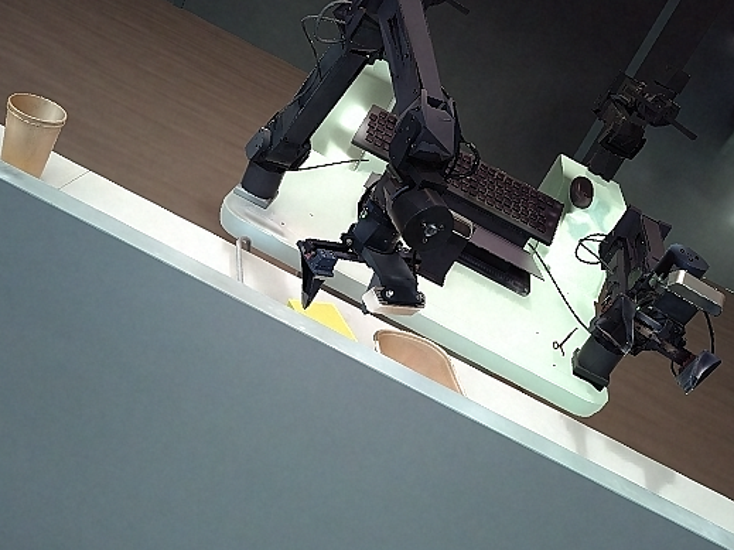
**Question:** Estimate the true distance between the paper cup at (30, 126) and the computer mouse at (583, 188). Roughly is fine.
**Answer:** roughly 43 inches

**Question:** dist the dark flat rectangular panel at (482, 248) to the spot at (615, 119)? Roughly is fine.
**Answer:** roughly 25 inches

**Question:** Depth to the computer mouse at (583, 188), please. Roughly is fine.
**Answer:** roughly 69 inches

